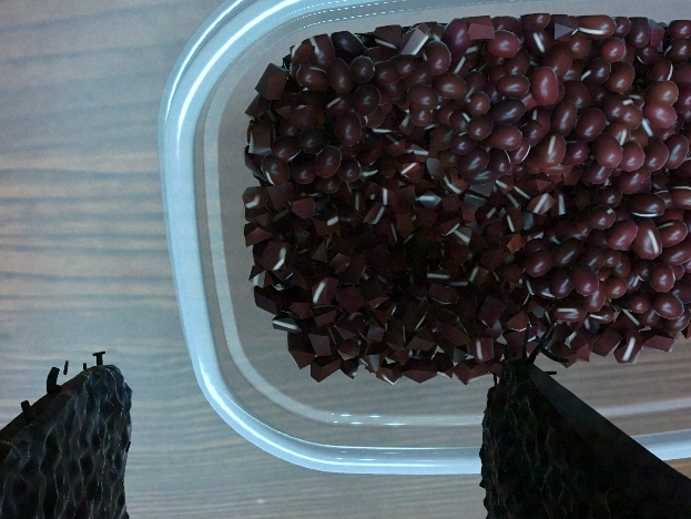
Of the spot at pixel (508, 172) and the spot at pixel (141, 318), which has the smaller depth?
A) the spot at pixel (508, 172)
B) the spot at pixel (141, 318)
A
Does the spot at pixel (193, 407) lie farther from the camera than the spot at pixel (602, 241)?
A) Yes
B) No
A
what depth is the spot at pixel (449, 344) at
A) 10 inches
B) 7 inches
B
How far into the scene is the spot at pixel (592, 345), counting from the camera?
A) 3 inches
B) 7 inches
B
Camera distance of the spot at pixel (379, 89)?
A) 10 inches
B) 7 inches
B
